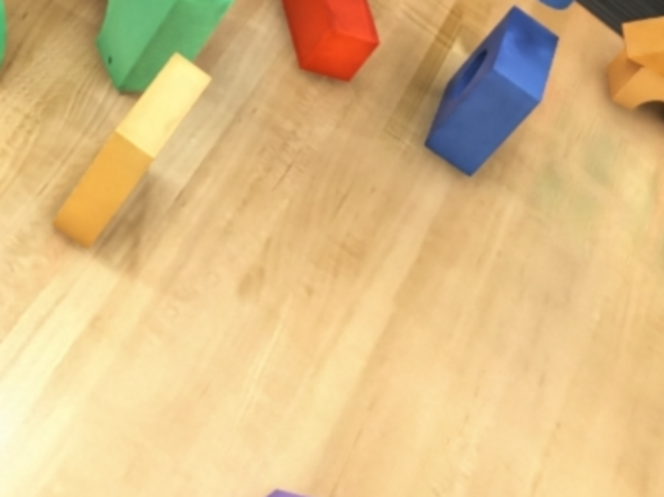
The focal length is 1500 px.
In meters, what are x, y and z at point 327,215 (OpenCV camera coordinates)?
(-0.003, -0.019, 0.849)

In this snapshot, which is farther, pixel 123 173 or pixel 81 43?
pixel 81 43

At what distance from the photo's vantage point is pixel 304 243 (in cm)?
82.5

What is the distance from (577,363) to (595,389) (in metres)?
0.019

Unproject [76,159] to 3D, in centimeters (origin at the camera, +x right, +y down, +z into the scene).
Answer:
(-13.1, -4.5, 77.0)

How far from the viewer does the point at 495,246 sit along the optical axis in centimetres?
91.6

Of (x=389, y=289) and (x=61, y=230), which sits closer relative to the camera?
(x=61, y=230)

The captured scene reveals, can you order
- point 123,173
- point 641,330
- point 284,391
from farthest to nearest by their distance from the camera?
point 641,330, point 284,391, point 123,173

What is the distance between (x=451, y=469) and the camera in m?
0.780

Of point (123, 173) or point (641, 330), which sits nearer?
point (123, 173)

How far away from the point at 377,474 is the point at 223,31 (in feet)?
0.980

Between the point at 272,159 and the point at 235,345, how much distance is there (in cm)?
14.3

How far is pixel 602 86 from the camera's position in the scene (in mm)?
1102

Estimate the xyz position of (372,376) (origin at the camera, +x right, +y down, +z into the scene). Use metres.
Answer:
(0.022, 0.068, 0.791)

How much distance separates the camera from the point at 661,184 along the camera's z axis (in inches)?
41.88

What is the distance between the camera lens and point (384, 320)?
82.2 cm

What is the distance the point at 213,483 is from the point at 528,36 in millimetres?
380

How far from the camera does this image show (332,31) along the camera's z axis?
2.933 feet

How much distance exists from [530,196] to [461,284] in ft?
0.391

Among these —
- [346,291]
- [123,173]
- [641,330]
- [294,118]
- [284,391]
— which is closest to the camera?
[123,173]

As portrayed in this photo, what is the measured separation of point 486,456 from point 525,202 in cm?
21.8

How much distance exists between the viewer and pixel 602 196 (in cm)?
101.4

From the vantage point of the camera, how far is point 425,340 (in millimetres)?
830
